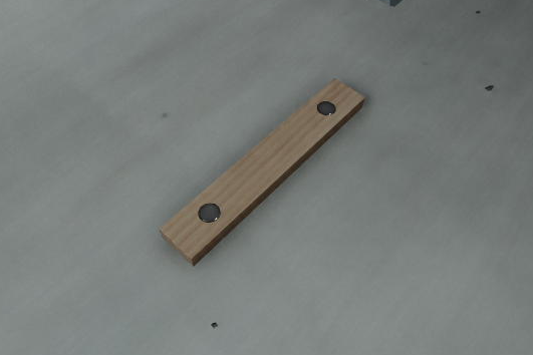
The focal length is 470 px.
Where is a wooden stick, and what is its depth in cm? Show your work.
Location: (211, 223)
Edges: (249, 152), (280, 185)
Span in the image = sqrt((280 - 249)^2 + (185 - 152)^2) = 45 px
Physical span ≈ 1.8 cm
Depth = focal length * physical span / span in the image = 470 * 1.8 / 45 = 18.8 cm
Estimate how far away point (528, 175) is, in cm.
19.7
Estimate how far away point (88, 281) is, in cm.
16.8
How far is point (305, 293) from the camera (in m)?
0.167
